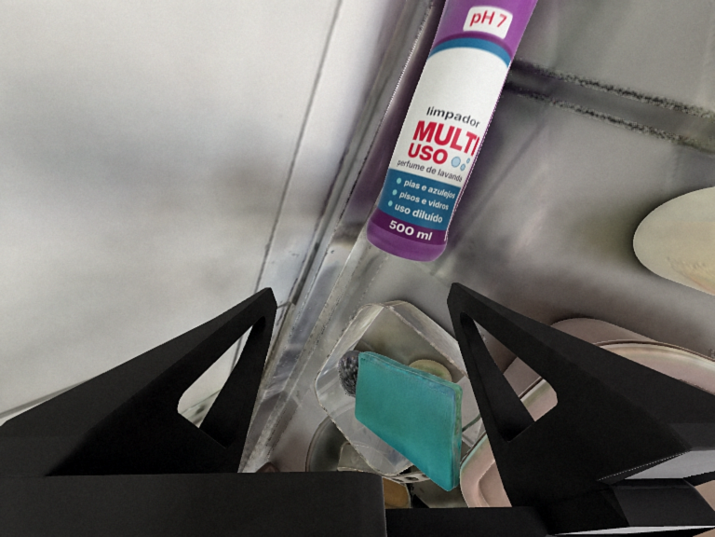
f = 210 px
the purple cleaner bottle near [429, 172] distance from viewpoint (cm) = 14
depth order the teal sponge near [394, 387] vs the pink container near [601, 329] - farther = teal sponge
depth to the point at [94, 370] (cm) = 14
closer one (the point at [249, 159], the point at [13, 179]) = point at [13, 179]
estimated 3D distance, the point at [278, 207] to the purple cleaner bottle near [429, 172] (cm) = 12
Distance (the point at [502, 431], the point at [13, 179]) (cm) = 20
